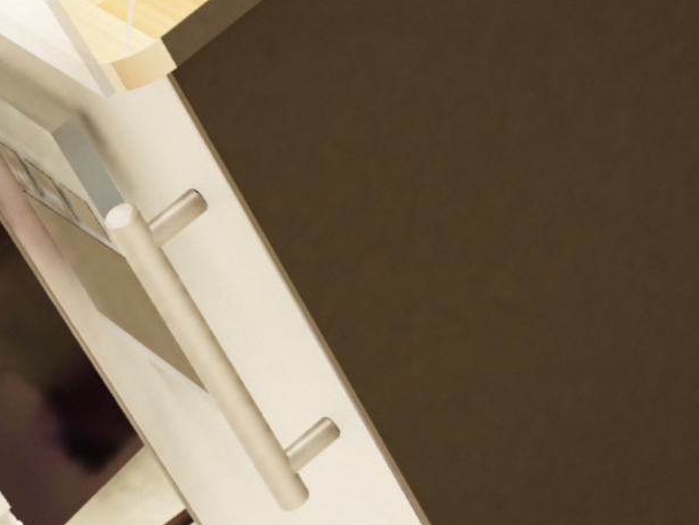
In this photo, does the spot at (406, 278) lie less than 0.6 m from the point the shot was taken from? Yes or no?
no
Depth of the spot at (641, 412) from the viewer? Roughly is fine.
~1.00 m
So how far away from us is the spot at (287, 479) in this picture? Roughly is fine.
~0.97 m
